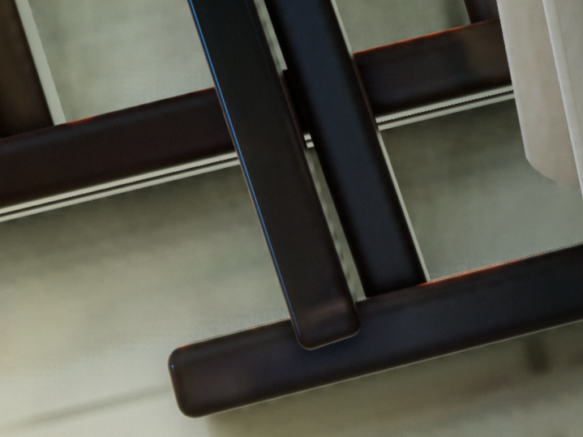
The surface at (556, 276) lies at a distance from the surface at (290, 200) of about 8.8 centimetres.
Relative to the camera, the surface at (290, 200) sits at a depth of 92.8 centimetres.
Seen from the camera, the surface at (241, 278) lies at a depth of 102.2 centimetres.
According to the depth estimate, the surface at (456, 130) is 104.1 centimetres from the camera.
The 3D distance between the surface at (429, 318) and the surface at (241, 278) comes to 11.5 centimetres.
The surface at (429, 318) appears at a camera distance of 92.6 centimetres.
